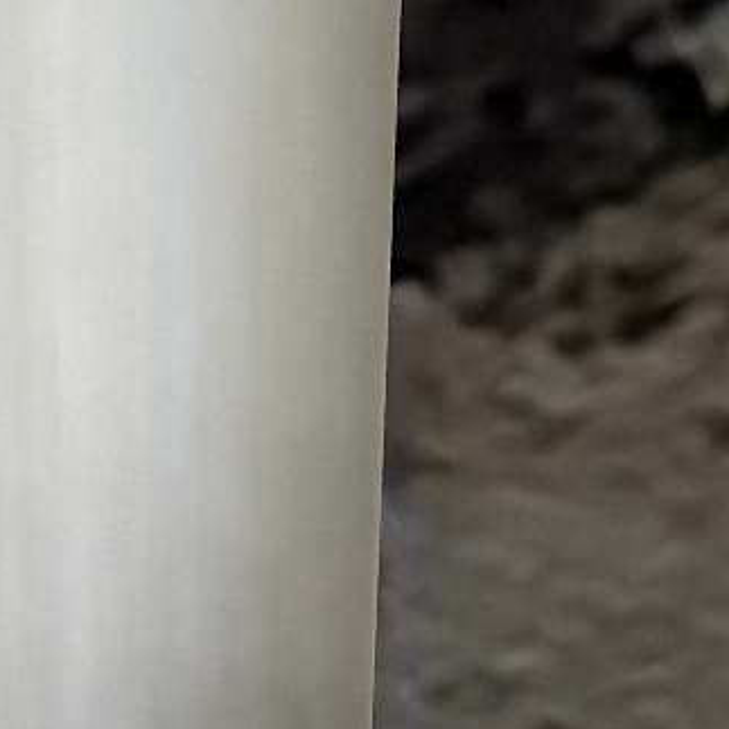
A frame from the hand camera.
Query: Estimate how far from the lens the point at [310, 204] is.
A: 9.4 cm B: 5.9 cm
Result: B
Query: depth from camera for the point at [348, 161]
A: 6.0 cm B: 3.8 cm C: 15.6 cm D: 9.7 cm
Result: A
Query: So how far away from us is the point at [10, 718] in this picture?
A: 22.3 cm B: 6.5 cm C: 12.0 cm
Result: B
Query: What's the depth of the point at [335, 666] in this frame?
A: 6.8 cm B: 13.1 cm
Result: A
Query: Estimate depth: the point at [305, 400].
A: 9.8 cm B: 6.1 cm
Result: B
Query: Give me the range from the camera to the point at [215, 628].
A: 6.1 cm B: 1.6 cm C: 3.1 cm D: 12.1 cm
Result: A
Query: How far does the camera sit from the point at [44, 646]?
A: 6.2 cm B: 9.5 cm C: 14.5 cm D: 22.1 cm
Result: A
